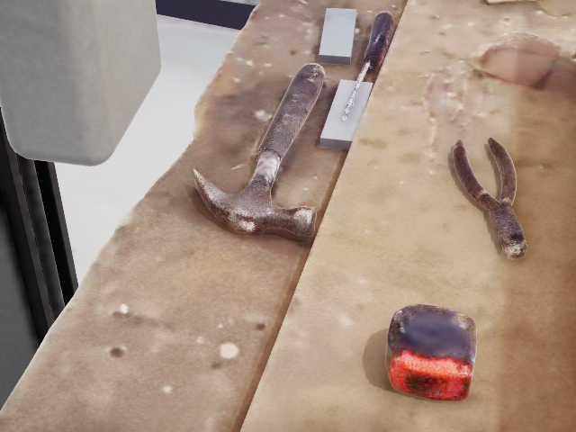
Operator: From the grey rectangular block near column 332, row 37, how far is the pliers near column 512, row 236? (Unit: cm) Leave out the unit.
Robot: 39.2
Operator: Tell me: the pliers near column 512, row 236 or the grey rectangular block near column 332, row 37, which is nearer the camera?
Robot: pliers
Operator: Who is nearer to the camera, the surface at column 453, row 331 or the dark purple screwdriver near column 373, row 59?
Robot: surface at column 453, row 331
